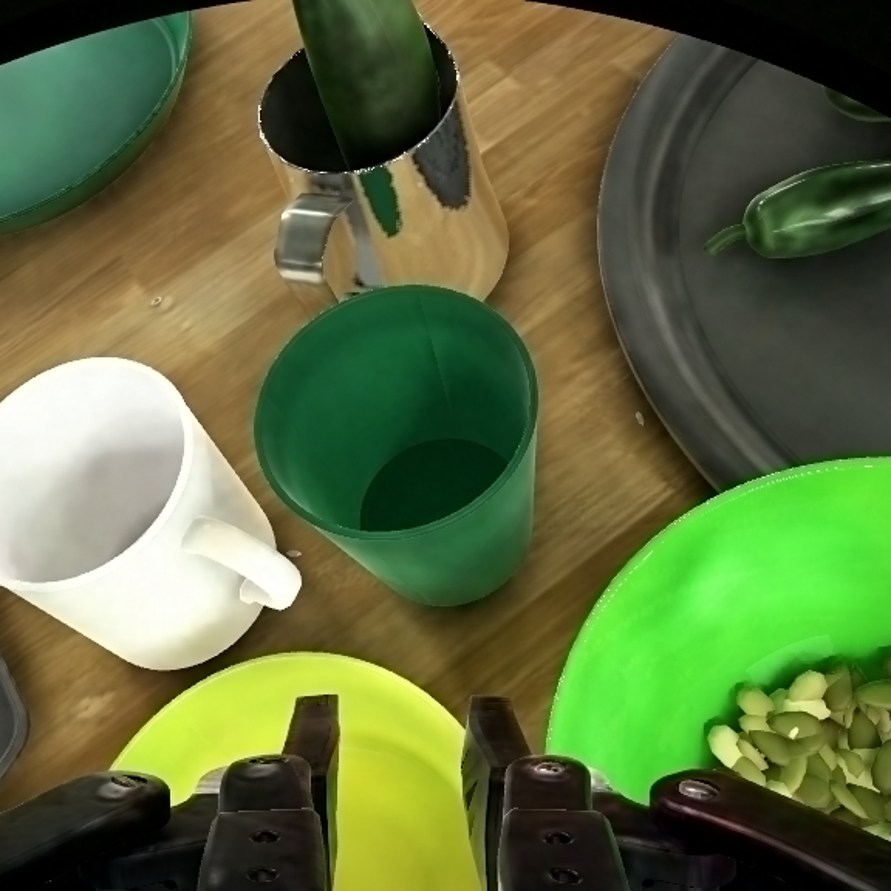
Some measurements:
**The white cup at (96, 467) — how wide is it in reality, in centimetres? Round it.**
7 centimetres

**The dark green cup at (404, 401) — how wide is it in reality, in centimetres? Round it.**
8 centimetres

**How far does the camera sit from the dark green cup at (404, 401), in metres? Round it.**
0.32 metres

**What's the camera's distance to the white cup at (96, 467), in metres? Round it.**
0.34 metres

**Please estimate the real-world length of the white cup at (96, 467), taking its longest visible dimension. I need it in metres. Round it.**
0.10 metres

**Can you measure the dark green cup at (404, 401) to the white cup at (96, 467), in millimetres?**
103 millimetres

